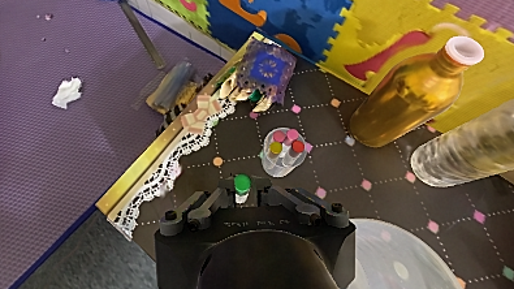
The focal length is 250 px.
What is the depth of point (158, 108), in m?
0.69
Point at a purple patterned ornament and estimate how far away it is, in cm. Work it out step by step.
Pixel: (266, 63)
Endpoints: (246, 100), (269, 42)
Span in the image = sqrt((269 - 246)^2 + (100 - 42)^2) = 62 px
True span ≈ 11.1 cm
Depth = focal length * true span / span in the image = 250 * 11.1 / 62 = 44.8 cm
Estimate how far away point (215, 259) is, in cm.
8.5
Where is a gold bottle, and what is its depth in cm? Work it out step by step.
Pixel: (392, 108)
Endpoints: (350, 127), (463, 63)
Span in the image = sqrt((463 - 350)^2 + (127 - 63)^2) = 130 px
True span ≈ 17.3 cm
Depth = focal length * true span / span in the image = 250 * 17.3 / 130 = 33.3 cm
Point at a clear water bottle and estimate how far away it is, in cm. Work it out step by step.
Pixel: (479, 142)
Endpoints: (485, 113), (501, 172)
Span in the image = sqrt((501 - 485)^2 + (172 - 113)^2) = 61 px
True span ≈ 7.0 cm
Depth = focal length * true span / span in the image = 250 * 7.0 / 61 = 28.7 cm
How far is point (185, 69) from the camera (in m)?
0.72
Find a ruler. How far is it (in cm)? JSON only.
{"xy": [150, 51], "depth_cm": 80.1}
